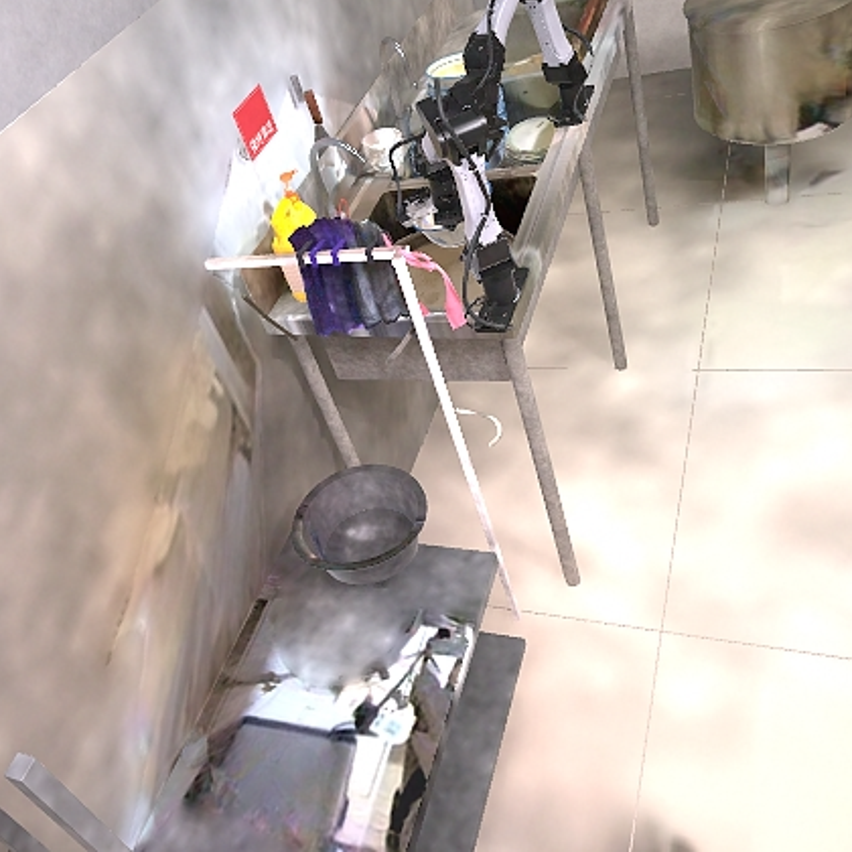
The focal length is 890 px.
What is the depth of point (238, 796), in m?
1.670
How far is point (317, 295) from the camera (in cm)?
182.7
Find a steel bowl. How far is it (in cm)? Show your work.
Position in the image: (366, 534)
Opposite edges: (342, 581), (374, 464)
Span in the image = sqrt((374 - 342)^2 + (581 - 464)^2) = 121 px
Actual span: about 27.6 cm
Distance = focal length * actual span / span in the image = 890 * 27.6 / 121 = 203.0 cm
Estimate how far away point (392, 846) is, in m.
1.505
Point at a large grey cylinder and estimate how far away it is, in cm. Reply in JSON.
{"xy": [810, 59], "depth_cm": 266.1}
